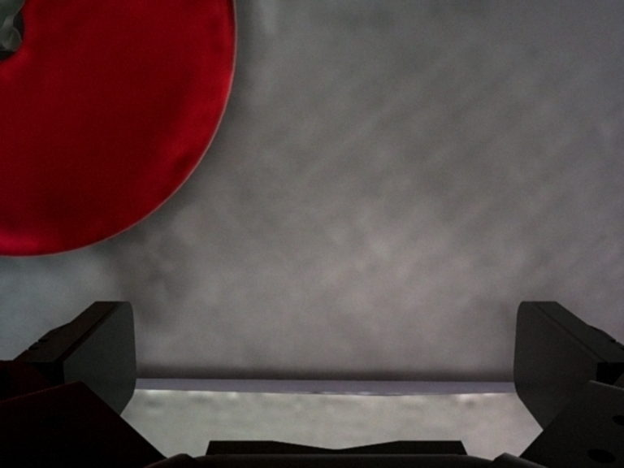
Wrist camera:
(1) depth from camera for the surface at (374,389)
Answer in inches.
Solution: 5.8 inches
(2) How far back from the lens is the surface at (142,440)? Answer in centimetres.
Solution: 6.0 centimetres
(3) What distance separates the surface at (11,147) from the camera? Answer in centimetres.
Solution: 12.4 centimetres
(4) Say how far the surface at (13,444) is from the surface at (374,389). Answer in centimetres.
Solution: 10.0 centimetres
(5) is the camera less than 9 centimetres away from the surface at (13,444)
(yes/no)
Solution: yes
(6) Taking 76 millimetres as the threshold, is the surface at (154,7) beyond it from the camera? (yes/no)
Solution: yes
